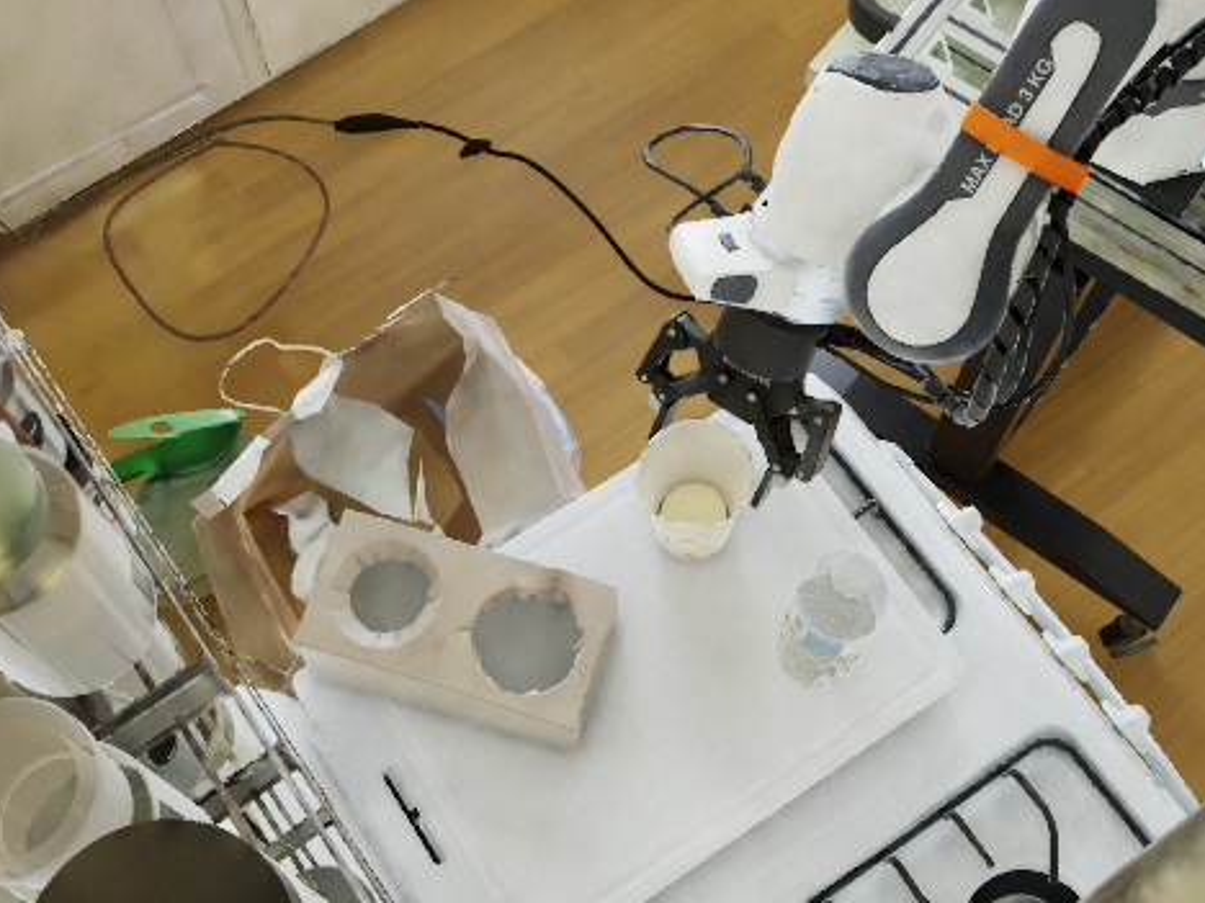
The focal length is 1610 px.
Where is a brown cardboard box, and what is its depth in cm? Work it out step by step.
Pixel: (549, 667)
Opposite edges: (314, 586), (604, 671)
Span in pixels = √((604 - 314)² + (671 - 586)²) = 302 px
Real span ≈ 22.8 cm
Depth = focal length · real span / span in pixels = 1610 · 22.8 / 302 = 121.5 cm
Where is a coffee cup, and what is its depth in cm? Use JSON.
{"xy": [699, 438], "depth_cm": 123.3}
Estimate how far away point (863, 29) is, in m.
1.608
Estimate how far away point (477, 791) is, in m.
1.210
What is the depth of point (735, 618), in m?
1.260
